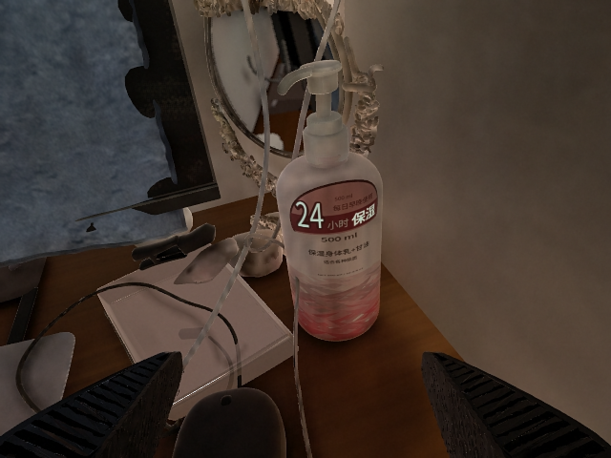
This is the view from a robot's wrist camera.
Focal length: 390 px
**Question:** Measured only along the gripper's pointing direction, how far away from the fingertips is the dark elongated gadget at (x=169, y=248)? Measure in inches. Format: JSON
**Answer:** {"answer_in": 6.6}

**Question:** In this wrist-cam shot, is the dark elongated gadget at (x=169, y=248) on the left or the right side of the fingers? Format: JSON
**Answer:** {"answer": "left"}

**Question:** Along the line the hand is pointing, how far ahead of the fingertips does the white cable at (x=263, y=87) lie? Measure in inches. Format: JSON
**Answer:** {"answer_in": 5.8}

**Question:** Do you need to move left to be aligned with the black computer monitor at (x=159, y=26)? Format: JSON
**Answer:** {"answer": true}

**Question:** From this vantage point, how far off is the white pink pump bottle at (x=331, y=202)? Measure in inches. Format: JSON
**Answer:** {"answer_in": 8.3}

